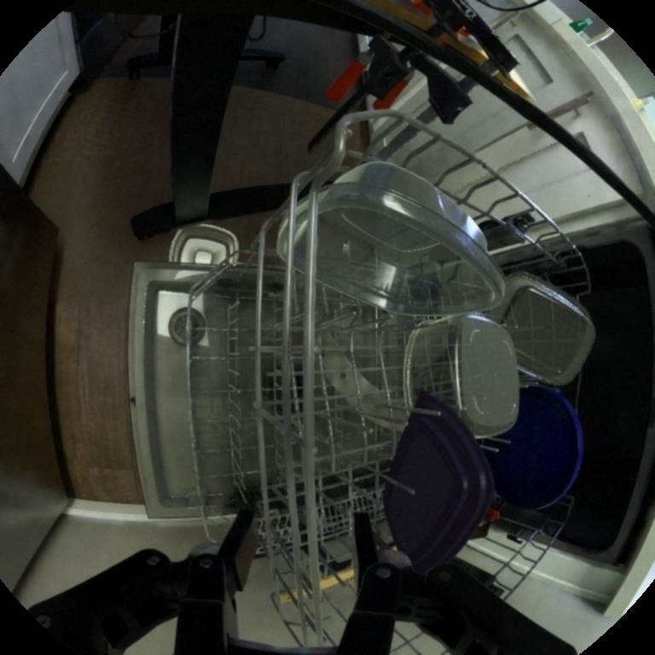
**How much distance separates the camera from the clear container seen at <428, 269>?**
283 mm.

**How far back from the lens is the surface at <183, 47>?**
173 mm.

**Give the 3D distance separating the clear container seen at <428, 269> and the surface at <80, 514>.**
983 mm.

